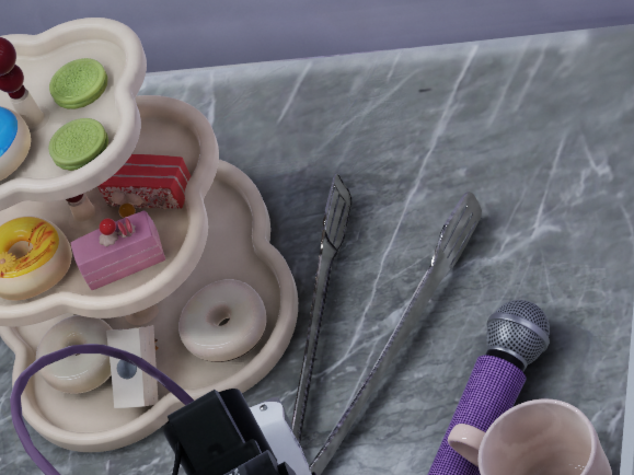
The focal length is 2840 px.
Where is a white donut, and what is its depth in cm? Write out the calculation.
Position in the image: (206, 338)
Endpoints: (182, 342), (262, 302)
Apparent size = √((262 - 182)² + (342 - 302)²) = 89 px
True size ≈ 7.3 cm
Distance = focal length × true size / apparent size = 2840 × 7.3 / 89 = 232.9 cm
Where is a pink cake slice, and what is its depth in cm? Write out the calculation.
Position in the image: (115, 254)
Endpoints: (76, 264), (157, 230)
Apparent size = √((157 - 76)² + (264 - 230)²) = 88 px
True size ≈ 7.0 cm
Distance = focal length × true size / apparent size = 2840 × 7.0 / 88 = 225.9 cm
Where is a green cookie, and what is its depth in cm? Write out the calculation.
Position in the image: (68, 80)
Endpoints: (52, 96), (105, 70)
Apparent size = √((105 - 52)² + (96 - 70)²) = 59 px
True size ≈ 4.5 cm
Distance = focal length × true size / apparent size = 2840 × 4.5 / 59 = 216.6 cm
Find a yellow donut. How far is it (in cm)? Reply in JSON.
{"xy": [13, 261], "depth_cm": 223.6}
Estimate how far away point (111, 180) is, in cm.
225.6
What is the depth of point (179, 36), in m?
2.543
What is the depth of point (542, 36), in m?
2.394
